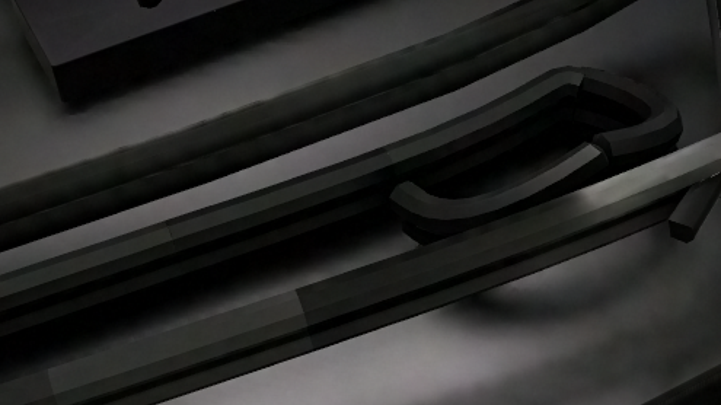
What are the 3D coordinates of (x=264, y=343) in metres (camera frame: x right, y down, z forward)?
(-0.018, 0.026, 0.240)

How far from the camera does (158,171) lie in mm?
282

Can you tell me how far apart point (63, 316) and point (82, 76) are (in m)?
0.070

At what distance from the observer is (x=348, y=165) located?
28.4 cm

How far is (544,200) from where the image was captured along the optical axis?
26.4 centimetres

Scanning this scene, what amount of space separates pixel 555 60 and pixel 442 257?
10.4 cm

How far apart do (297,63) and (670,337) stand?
0.118 meters

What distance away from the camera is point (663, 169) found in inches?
9.83

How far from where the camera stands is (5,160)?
31.2cm

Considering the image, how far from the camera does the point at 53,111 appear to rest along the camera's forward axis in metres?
0.322

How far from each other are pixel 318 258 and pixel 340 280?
0.166 feet

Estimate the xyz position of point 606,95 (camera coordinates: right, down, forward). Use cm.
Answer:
(5.7, -2.5, 29.7)

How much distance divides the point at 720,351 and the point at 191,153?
0.398 feet

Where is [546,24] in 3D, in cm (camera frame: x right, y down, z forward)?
(4.4, -4.2, 30.3)

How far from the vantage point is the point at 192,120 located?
1.045 feet

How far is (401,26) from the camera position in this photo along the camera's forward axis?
33.8 centimetres

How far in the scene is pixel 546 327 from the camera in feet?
0.909
